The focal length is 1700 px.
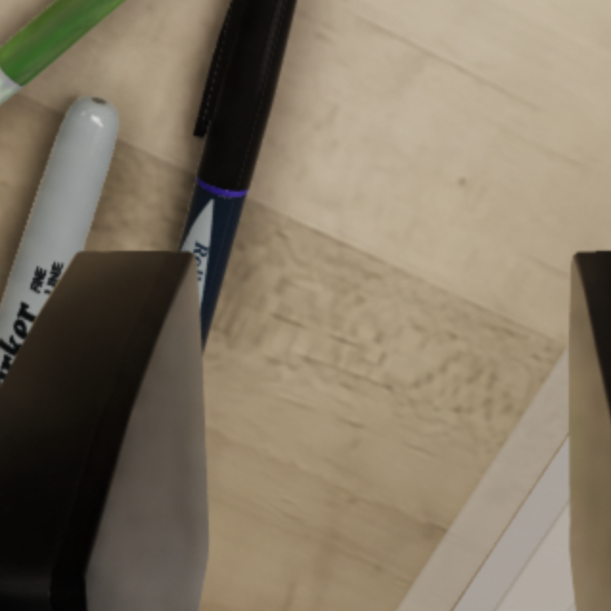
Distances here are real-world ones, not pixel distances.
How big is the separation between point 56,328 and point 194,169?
0.25 m

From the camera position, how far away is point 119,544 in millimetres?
77

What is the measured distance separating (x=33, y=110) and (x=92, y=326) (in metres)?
0.25

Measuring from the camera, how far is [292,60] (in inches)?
12.81

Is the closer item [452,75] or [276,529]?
[452,75]

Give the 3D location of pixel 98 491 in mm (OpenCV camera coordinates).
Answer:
(-9, 8, 74)

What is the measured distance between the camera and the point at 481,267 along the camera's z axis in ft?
1.12

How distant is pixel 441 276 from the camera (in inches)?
13.52

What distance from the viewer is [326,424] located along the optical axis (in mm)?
358

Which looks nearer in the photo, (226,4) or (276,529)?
(226,4)

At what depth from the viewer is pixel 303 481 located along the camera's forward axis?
36.4cm

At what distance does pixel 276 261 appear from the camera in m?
0.34

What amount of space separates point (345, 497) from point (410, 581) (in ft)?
0.08

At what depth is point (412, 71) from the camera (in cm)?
32.5

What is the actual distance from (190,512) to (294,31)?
0.759 feet

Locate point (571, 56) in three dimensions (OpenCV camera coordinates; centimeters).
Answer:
(5.1, -4.8, 32.3)
